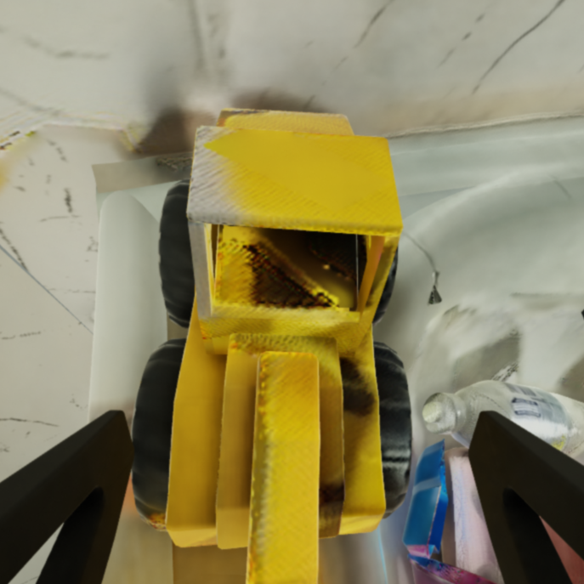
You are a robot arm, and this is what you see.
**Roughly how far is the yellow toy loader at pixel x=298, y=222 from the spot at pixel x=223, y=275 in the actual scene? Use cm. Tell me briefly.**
Looks like 2.8 cm.

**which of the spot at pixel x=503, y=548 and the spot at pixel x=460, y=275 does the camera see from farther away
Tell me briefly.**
Probably the spot at pixel x=460, y=275.

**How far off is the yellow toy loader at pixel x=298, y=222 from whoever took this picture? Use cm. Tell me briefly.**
Around 7.5 cm.

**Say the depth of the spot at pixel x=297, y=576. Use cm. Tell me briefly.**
6.8 cm, roughly.

